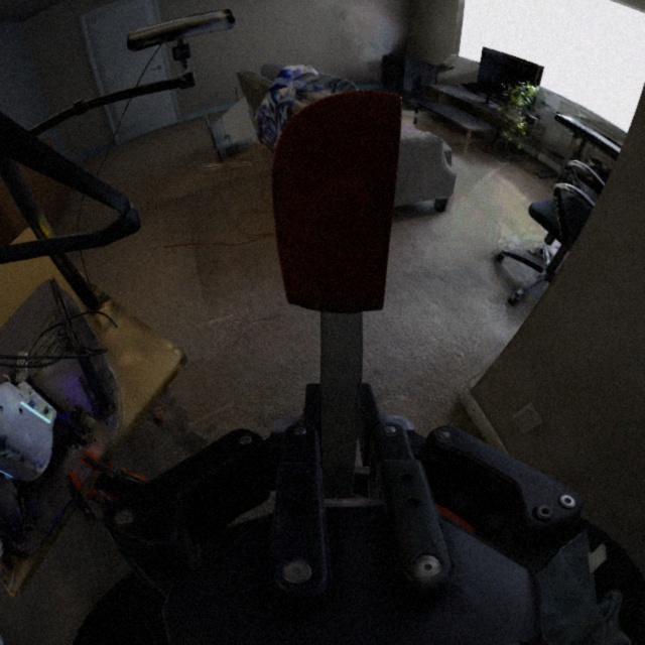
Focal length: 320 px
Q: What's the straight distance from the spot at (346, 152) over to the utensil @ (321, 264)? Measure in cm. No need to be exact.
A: 4 cm.
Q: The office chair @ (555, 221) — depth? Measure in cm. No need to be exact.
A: 113 cm.
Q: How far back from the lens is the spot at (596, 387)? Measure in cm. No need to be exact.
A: 58 cm.
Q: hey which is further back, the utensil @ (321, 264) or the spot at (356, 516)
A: The utensil @ (321, 264).
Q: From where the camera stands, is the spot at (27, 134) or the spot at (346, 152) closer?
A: The spot at (27, 134).
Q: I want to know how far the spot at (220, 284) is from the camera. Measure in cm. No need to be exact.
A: 166 cm.
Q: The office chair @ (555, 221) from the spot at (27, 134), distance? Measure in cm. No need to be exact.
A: 162 cm.
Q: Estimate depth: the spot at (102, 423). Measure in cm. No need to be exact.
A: 45 cm.
